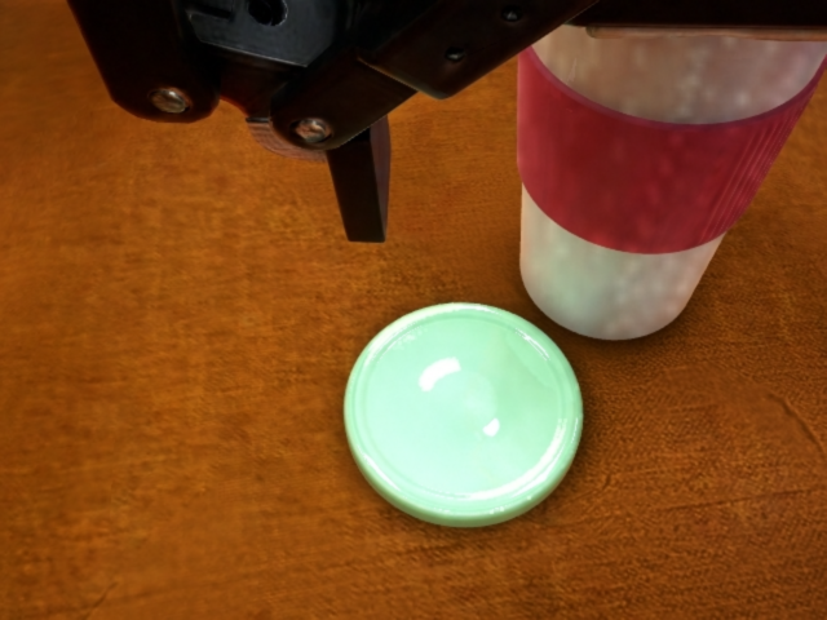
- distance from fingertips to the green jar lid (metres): 0.13
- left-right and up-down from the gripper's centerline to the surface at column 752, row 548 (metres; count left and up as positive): (-0.07, -0.05)
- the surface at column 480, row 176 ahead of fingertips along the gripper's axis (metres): 0.17
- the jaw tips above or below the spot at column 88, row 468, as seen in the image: above
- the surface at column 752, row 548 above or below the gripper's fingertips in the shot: below
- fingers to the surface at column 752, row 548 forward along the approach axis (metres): 0.14
